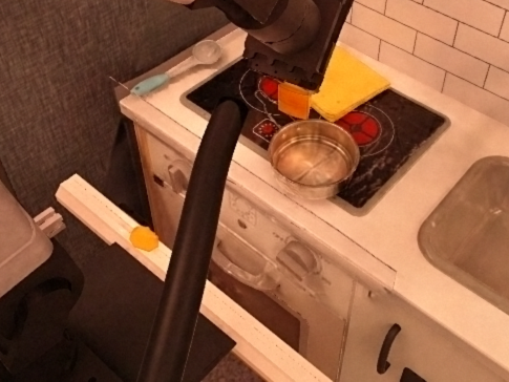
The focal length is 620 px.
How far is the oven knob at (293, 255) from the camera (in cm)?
67.0
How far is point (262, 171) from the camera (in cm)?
68.5
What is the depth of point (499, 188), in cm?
72.8
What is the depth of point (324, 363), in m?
0.80
